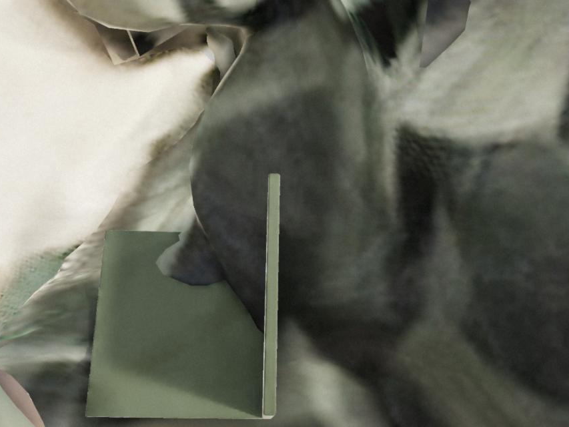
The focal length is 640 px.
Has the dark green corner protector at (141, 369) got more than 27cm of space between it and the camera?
no

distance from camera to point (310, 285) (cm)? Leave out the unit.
14.5

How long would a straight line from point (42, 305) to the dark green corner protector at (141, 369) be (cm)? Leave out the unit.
3.3

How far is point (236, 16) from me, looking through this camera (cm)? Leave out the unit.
15.8

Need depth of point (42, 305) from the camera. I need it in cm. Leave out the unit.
16.4

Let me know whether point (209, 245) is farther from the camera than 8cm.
yes

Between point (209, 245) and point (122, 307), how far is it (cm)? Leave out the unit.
2.6

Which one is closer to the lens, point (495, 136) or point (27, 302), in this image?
point (495, 136)

